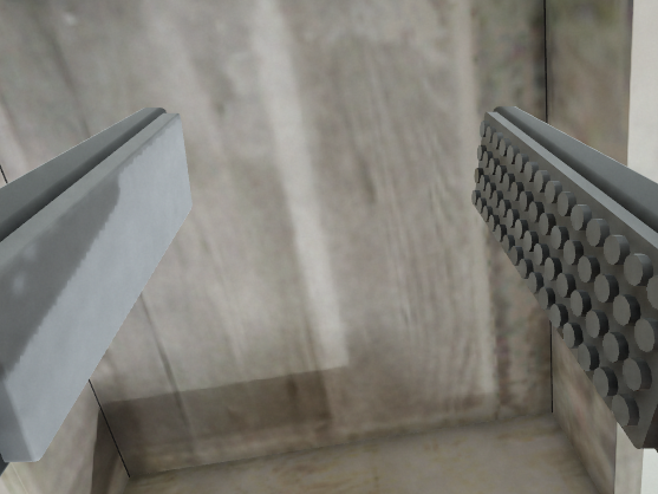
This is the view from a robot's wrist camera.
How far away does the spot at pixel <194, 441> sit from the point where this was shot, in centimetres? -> about 30.6 cm
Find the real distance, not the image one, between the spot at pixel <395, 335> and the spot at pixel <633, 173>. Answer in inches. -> about 8.8 in
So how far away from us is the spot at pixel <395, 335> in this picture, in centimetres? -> about 27.7 cm
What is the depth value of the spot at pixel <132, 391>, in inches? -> about 11.4 in
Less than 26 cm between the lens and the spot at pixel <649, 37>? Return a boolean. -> true
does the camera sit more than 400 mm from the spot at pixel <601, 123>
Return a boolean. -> false
